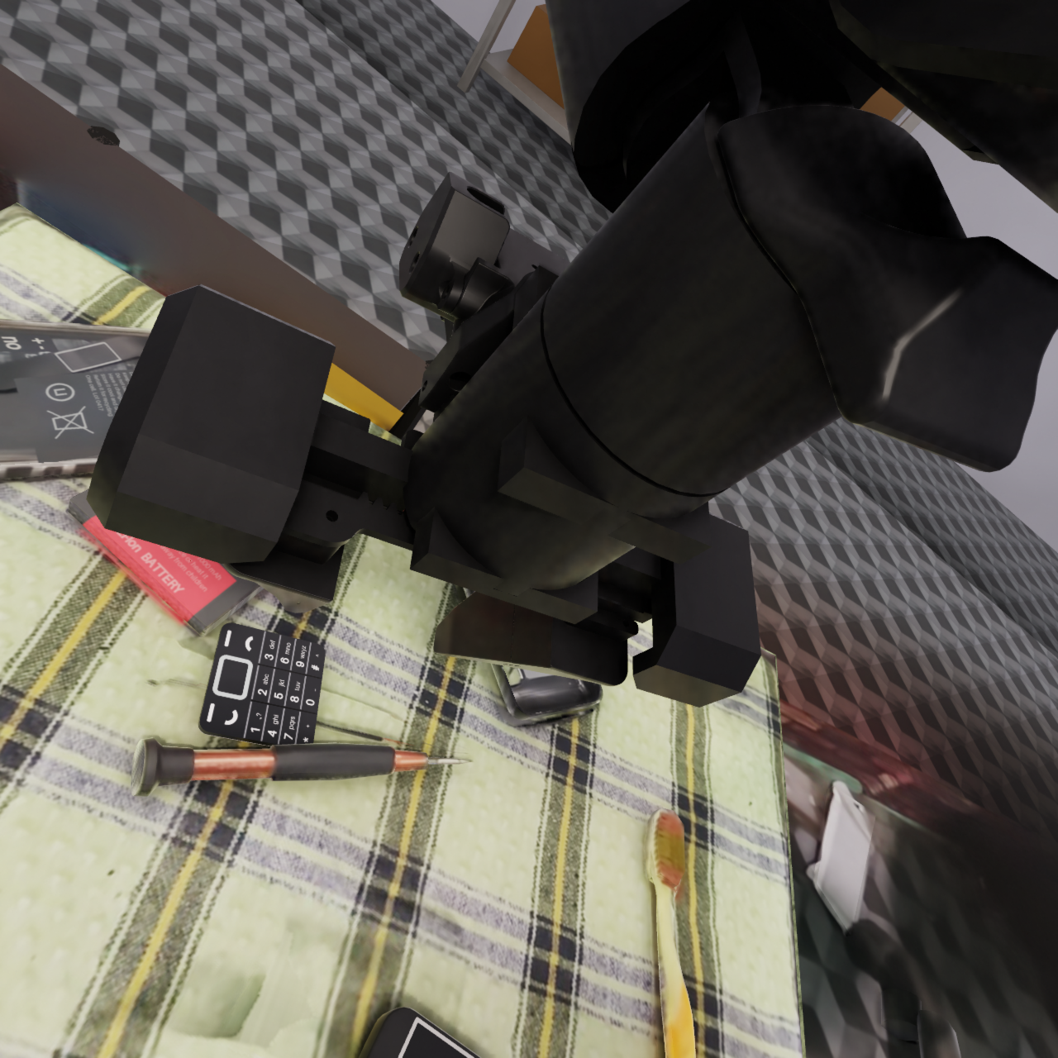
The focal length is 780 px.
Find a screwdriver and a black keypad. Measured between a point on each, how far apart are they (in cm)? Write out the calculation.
Screwdriver: at (332, 765), depth ≈ 28.8 cm
Black keypad: at (278, 701), depth ≈ 29.9 cm
Gap across the image ≈ 3.2 cm
Depth gap = 29.9 - 28.8 = 1.1 cm
Straight-line distance = sqrt(gap across the image^2 + depth gap^2) = sqrt(3.2^2 + 1.1^2) = 3.4 cm
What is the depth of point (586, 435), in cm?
14.7
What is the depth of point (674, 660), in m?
0.222
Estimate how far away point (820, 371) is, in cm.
12.2
